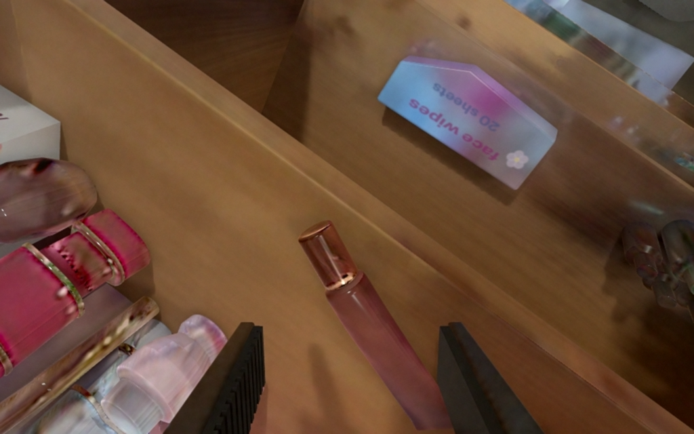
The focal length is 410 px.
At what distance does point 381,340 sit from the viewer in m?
0.171

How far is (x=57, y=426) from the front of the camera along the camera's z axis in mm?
212

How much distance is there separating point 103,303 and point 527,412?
265mm

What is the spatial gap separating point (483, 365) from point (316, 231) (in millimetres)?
78

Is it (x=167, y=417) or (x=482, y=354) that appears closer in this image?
(x=482, y=354)

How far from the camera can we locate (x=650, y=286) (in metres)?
0.406

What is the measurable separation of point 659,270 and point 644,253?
0.84 inches

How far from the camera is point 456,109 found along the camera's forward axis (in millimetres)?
434

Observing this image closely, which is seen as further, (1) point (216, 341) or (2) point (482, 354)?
(1) point (216, 341)

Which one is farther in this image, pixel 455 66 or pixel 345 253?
pixel 455 66

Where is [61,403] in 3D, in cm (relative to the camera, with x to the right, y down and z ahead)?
(-15.3, 10.0, 22.1)

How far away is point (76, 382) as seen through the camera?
23.2 centimetres

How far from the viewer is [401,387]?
0.185 metres

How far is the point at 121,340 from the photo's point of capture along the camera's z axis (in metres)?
0.242

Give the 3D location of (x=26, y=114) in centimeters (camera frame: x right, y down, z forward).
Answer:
(-16.4, -5.2, 21.1)

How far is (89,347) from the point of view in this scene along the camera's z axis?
0.745 feet

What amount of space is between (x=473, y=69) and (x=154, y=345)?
38.1 centimetres
